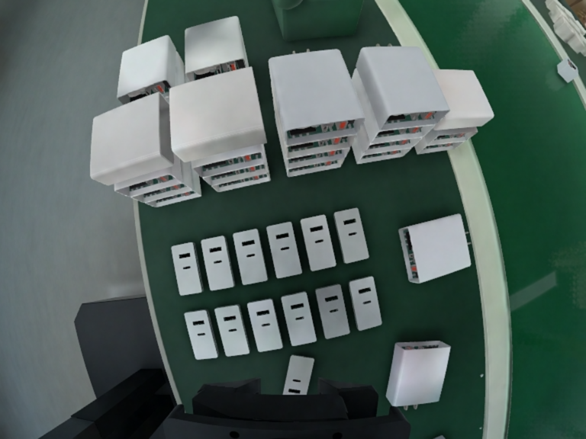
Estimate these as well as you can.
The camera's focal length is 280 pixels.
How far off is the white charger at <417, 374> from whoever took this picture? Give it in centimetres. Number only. 21.4
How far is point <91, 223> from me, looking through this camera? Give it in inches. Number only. 39.5
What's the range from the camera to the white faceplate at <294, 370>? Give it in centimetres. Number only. 23.6
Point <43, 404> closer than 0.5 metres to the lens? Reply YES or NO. NO
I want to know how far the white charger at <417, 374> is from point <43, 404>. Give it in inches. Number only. 76.0
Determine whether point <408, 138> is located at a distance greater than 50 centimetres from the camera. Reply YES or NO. NO
